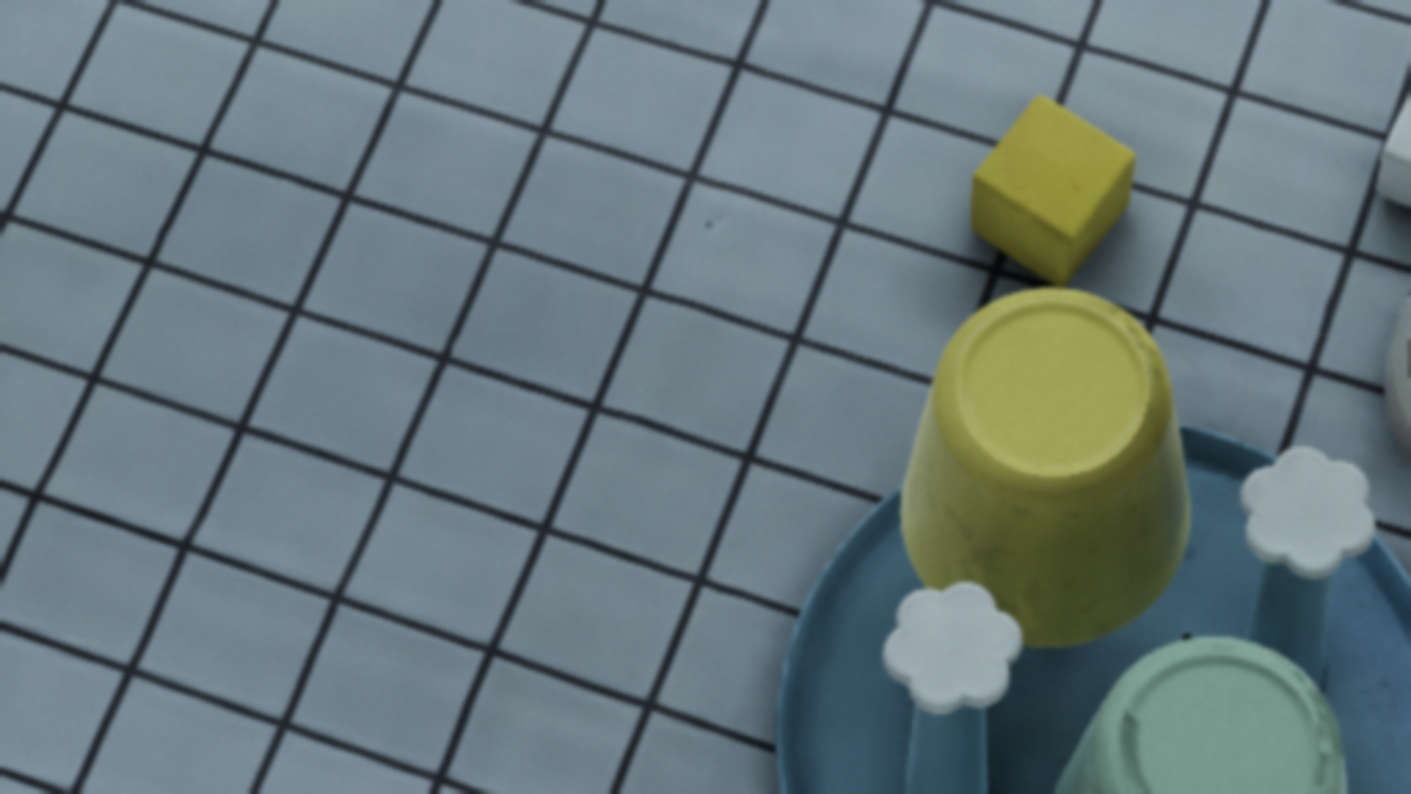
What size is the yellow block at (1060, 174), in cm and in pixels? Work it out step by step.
Real size ~ 4.5 cm
Edges: (1008, 254), (1093, 126)
Size in pixels = sqrt((1093 - 1008)**2 + (254 - 126)**2) = 154 px
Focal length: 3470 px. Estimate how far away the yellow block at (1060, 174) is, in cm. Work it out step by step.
Depth = focal length * real size / size in pixels = 3470 * 4.5 / 154 = 101.4 cm
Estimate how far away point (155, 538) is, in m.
0.984
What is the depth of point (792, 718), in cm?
94.6
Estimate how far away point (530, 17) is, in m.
1.044
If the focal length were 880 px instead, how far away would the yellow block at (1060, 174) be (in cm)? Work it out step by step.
Depth = focal length * real size / size in pixels = 880 * 4.5 / 154 = 25.7 cm
